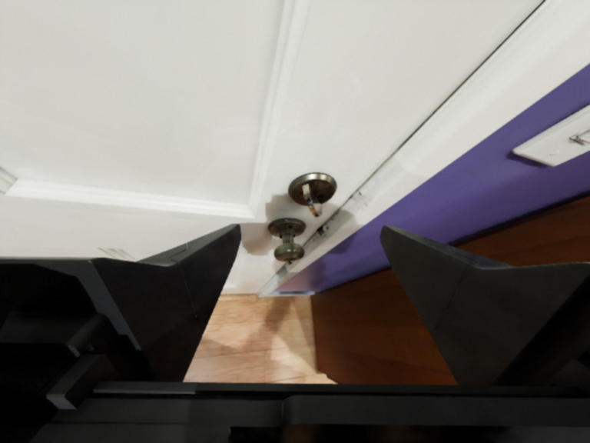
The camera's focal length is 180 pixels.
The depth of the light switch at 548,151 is 19.2 cm.
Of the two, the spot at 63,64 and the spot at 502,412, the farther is the spot at 63,64.
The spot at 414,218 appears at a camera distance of 33.0 cm.
